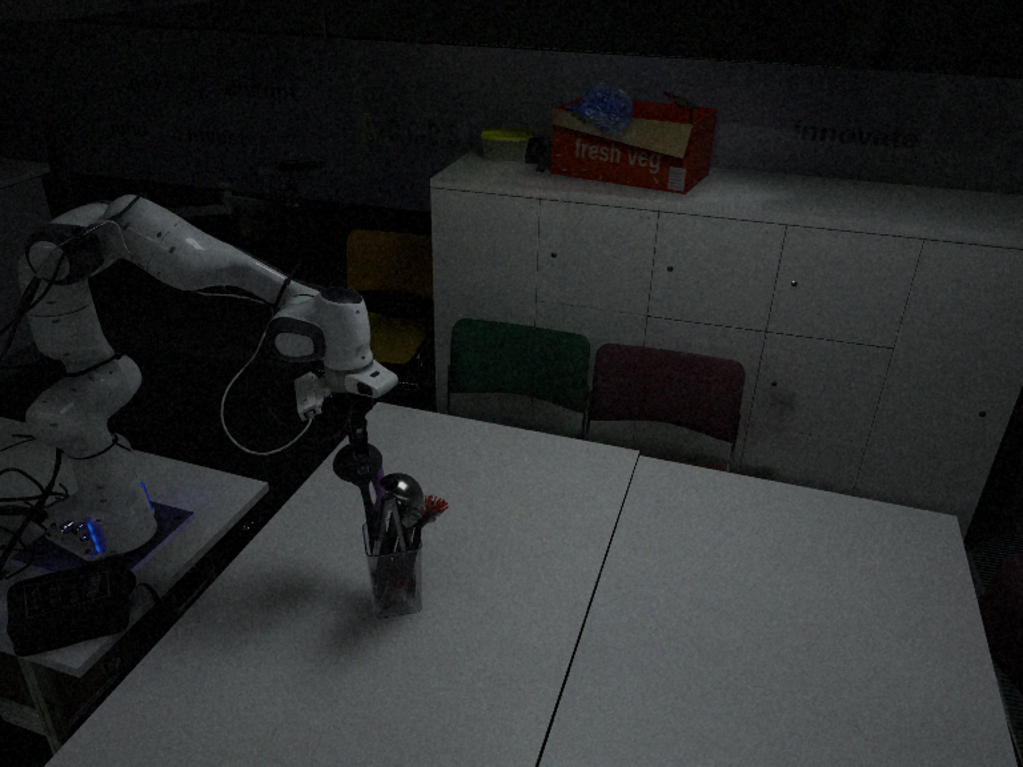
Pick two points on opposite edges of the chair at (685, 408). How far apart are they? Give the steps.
Actual size: about 47.8 cm
Edge pixels: (588, 392), (740, 417)
Size in the image = sqrt((740 - 588)^2 + (417 - 392)^2) = 154 px
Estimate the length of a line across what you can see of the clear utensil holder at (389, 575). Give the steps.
Actual size: about 10.2 cm
Edge pixels: (367, 571), (421, 564)
Size in the image = sqrt((421 - 367)^2 + (571 - 564)^2) = 54 px
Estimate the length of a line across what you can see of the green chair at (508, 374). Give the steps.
Actual size: about 49.0 cm
Edge pixels: (447, 365), (589, 388)
Size in the image = sqrt((589 - 447)^2 + (388 - 365)^2) = 144 px
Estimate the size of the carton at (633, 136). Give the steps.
Actual size: about 55.8 cm
Edge pixels: (553, 124), (712, 149)
Size in the image = sqrt((712 - 553)^2 + (149 - 124)^2) = 161 px
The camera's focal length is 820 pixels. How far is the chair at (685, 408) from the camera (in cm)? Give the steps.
Distance from the camera = focal length * actual size / size in the image = 820 * 47.8 / 154 = 254.5 cm
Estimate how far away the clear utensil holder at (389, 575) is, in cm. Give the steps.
Distance from the camera = focal length * actual size / size in the image = 820 * 10.2 / 54 = 154.9 cm
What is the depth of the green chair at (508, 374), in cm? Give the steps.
Distance from the camera = focal length * actual size / size in the image = 820 * 49.0 / 144 = 279.0 cm
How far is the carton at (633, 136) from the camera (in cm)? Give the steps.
Distance from the camera = focal length * actual size / size in the image = 820 * 55.8 / 161 = 284.2 cm
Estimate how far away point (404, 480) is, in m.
1.466
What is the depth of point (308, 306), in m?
1.404
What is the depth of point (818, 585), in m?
1.707
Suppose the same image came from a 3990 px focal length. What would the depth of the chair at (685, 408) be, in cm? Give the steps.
Distance from the camera = focal length * actual size / size in the image = 3990 * 47.8 / 154 = 1238.5 cm
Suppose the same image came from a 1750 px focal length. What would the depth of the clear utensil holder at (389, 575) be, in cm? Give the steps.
Distance from the camera = focal length * actual size / size in the image = 1750 * 10.2 / 54 = 330.6 cm
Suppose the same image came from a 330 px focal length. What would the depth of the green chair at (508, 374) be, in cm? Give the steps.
Distance from the camera = focal length * actual size / size in the image = 330 * 49.0 / 144 = 112.3 cm
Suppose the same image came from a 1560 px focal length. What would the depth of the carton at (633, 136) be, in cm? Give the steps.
Distance from the camera = focal length * actual size / size in the image = 1560 * 55.8 / 161 = 540.7 cm
